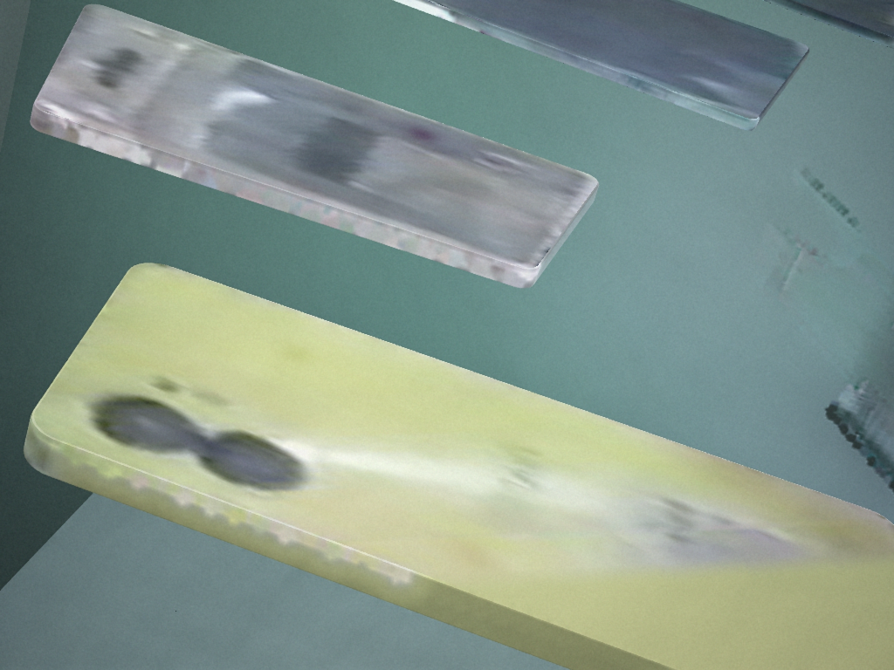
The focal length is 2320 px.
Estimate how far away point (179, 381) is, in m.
0.450
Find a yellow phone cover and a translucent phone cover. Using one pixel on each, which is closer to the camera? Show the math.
Yellow phone cover: at (532, 573), depth ≈ 42.6 cm
Translucent phone cover: at (478, 229), depth ≈ 54.9 cm
Compare the depths: 42.6 < 54.9
Answer: yellow phone cover
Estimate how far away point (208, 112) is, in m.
0.563
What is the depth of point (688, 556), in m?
0.446
